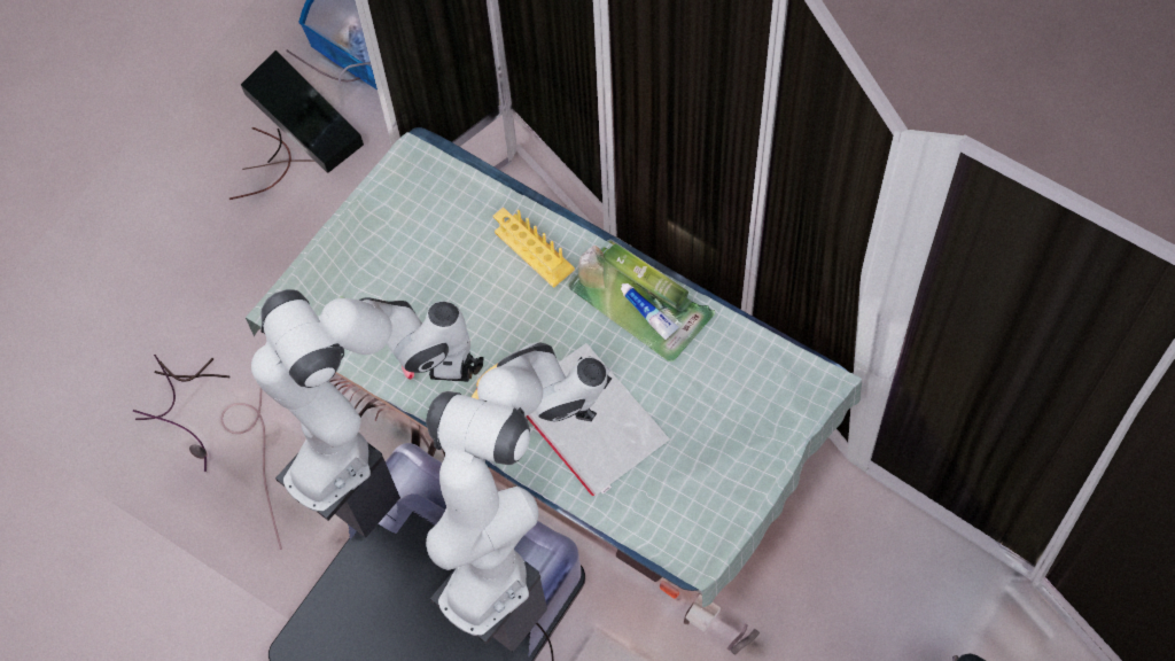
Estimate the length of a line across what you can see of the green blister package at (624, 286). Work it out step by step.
Real span: about 36.1 cm
Edges: (581, 255), (693, 337)
Span in pixels = sqrt((693 - 581)^2 + (337 - 255)^2) = 139 px
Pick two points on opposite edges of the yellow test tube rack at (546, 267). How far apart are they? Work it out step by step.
Real span: about 24.6 cm
Edges: (497, 212), (566, 277)
Span in pixels = sqrt((566 - 497)^2 + (277 - 212)^2) = 95 px
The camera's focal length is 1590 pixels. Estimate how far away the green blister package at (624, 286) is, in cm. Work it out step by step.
Distance from the camera = focal length * real span / span in pixels = 1590 * 36.1 / 139 = 412.9 cm
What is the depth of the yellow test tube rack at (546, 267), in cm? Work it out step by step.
Distance from the camera = focal length * real span / span in pixels = 1590 * 24.6 / 95 = 411.7 cm
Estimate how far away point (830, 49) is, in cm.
326.2
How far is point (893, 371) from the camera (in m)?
4.01
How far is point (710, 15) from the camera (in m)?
3.63
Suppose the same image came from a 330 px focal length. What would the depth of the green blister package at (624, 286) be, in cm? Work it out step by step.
Distance from the camera = focal length * real span / span in pixels = 330 * 36.1 / 139 = 85.7 cm
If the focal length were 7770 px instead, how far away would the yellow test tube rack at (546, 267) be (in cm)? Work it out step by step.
Distance from the camera = focal length * real span / span in pixels = 7770 * 24.6 / 95 = 2012.0 cm
